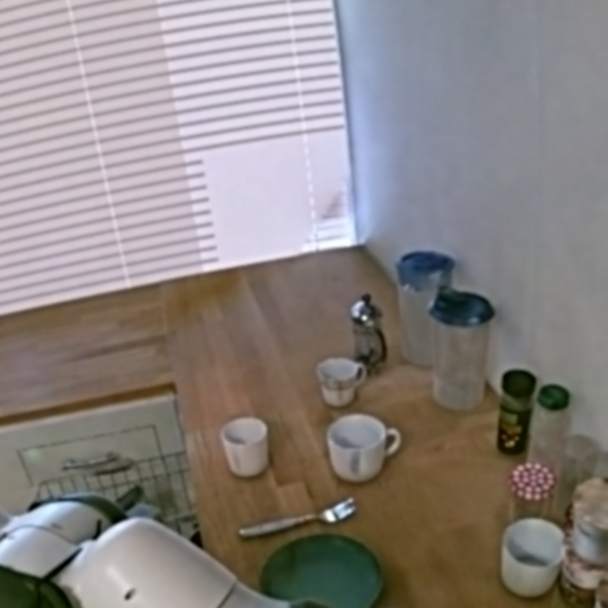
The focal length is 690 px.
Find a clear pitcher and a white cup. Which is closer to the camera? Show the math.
Clear pitcher: pixel (457, 387), depth ≈ 130.8 cm
White cup: pixel (522, 560), depth ≈ 98.2 cm
Compare the depths: 98.2 < 130.8
Closer to the camera: white cup
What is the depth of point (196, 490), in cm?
126.9
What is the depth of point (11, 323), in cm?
204.4
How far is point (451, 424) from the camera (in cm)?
130.8
